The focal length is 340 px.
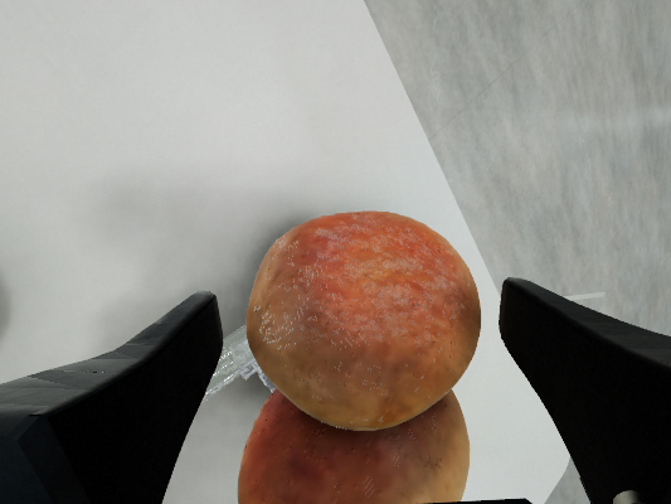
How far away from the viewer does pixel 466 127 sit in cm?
119.3

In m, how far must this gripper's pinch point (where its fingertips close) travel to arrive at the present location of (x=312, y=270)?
0.023

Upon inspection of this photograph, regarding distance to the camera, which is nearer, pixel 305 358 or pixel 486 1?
pixel 305 358

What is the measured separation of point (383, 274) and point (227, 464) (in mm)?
133

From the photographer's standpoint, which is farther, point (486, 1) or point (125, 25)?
point (486, 1)

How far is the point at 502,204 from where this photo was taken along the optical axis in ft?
4.473

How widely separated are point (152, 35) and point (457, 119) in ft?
3.965

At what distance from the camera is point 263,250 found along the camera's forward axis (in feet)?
0.532

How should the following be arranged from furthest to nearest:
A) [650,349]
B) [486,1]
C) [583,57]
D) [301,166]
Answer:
[583,57]
[486,1]
[301,166]
[650,349]

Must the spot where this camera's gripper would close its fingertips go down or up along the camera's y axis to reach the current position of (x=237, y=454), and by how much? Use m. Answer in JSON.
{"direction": "down", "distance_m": 0.082}

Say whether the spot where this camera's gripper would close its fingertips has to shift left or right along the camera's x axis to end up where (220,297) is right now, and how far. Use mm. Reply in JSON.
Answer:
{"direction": "left", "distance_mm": 61}

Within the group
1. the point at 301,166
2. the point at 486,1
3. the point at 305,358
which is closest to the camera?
the point at 305,358

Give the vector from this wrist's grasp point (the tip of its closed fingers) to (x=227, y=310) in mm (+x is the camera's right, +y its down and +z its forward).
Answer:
(-59, 6, 37)

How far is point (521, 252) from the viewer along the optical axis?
1485 mm

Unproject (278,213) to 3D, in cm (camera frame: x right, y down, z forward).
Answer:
(-2.6, -1.8, 16.2)

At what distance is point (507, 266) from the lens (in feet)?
4.783

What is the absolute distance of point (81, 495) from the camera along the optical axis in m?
0.064

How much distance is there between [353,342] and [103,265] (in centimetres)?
10.0

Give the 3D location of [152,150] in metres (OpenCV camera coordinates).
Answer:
(-0.069, -0.039, 0.134)

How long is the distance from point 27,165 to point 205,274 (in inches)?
2.70

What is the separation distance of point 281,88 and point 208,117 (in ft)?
0.112

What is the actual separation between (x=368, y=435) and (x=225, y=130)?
12.9cm

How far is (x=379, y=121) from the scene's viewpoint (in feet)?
0.581

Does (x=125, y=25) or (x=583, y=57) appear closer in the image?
(x=125, y=25)

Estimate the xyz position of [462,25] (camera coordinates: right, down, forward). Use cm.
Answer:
(41.5, -73.3, 109.9)

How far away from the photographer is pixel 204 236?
0.489ft

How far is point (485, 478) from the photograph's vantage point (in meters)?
0.294
